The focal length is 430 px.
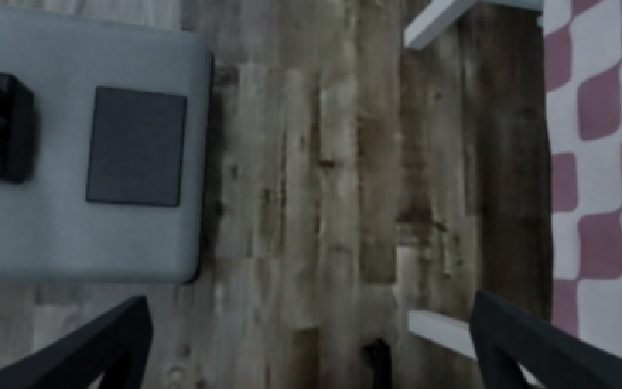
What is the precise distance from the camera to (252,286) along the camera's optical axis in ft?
3.17

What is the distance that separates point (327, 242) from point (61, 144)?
585 mm

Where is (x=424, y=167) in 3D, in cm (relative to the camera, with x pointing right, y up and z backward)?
(29.6, 7.0, -110.7)

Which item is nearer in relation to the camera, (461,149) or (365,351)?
(365,351)

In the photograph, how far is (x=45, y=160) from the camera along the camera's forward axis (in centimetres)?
70.1

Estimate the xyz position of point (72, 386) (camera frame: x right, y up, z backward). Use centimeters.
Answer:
(-4.5, -3.6, -8.1)

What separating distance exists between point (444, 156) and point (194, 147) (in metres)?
0.67

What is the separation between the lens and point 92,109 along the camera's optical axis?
2.385 feet

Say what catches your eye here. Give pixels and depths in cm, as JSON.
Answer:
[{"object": "black office chair", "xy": [382, 360], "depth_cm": 92.0}]

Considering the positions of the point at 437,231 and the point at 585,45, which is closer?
the point at 585,45

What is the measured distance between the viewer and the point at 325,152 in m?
1.04

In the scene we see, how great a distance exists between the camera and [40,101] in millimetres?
708

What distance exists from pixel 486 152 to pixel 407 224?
31.3cm

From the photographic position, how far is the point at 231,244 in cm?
96.3

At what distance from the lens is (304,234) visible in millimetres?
1008

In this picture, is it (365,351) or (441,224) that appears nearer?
(365,351)

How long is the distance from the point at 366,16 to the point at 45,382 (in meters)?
1.17

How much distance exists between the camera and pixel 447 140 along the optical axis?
1132 millimetres
